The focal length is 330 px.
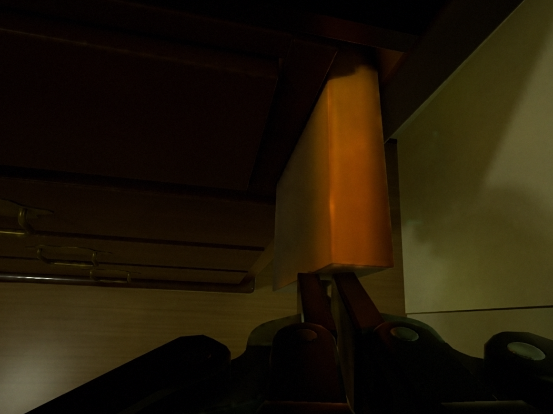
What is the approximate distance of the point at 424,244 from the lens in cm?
84.6

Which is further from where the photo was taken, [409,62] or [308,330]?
[409,62]

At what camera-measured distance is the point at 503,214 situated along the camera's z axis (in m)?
0.604

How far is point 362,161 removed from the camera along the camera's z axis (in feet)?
0.333

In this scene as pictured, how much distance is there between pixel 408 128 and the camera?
1.009 metres

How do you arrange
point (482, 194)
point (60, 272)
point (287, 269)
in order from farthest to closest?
point (482, 194) → point (60, 272) → point (287, 269)

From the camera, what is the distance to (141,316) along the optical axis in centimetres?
76.9

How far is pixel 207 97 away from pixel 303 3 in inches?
1.74

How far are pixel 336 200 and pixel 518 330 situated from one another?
2.062 ft

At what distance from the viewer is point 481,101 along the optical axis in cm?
70.1

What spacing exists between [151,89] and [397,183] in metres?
1.015

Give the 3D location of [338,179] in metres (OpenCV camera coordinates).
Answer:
(0.019, -0.008, 0.098)

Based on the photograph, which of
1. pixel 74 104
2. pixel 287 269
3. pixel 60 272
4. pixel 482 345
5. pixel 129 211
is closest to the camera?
pixel 74 104

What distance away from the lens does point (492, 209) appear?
0.631m

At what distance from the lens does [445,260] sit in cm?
75.3

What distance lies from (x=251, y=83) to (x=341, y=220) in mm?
52

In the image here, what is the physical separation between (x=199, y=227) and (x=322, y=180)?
0.597 ft

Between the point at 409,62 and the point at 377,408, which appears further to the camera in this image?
the point at 409,62

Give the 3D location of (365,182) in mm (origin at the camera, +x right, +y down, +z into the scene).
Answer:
(27, -8, 99)

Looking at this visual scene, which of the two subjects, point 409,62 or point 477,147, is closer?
point 409,62

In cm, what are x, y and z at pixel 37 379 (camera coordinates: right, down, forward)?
(-49.2, 35.5, 69.5)

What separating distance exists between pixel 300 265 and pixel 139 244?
0.866ft

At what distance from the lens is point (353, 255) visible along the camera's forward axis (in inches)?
3.57
